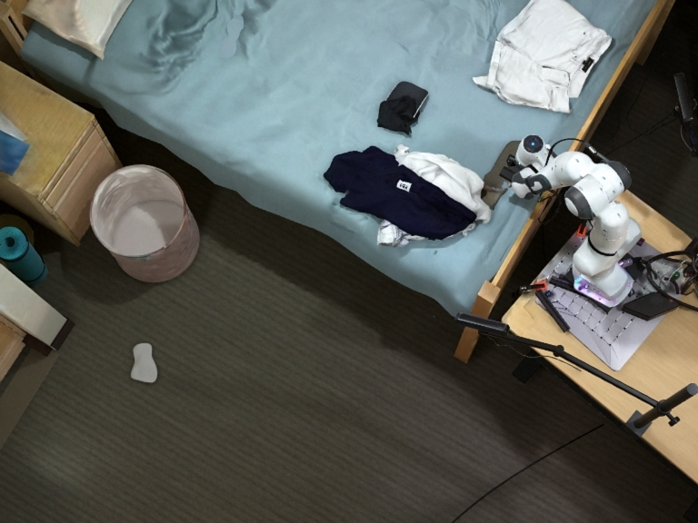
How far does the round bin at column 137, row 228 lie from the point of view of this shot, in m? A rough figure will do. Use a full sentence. The round bin at column 137, row 228 is at a depth of 5.4 m.
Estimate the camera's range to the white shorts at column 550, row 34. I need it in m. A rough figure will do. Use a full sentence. The white shorts at column 550, row 34 appears at a camera distance of 4.7 m.
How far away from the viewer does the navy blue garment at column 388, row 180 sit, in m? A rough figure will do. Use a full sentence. Looking through the camera, the navy blue garment at column 388, row 180 is about 4.5 m away.
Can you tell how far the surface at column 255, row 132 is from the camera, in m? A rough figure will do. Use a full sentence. Relative to the camera, the surface at column 255, row 132 sits at a depth of 4.6 m.
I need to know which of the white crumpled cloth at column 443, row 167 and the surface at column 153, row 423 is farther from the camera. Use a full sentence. Of the white crumpled cloth at column 443, row 167 and the surface at column 153, row 423, the more remote from the camera is the surface at column 153, row 423.
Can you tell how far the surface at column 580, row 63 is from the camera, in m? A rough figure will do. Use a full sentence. Measured from the camera, the surface at column 580, row 63 is 4.6 m away.
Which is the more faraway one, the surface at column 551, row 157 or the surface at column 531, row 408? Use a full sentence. As for the surface at column 551, row 157 and the surface at column 531, row 408, the farther away is the surface at column 531, row 408.
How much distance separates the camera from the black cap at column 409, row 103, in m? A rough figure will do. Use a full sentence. Looking through the camera, the black cap at column 409, row 103 is about 4.6 m away.
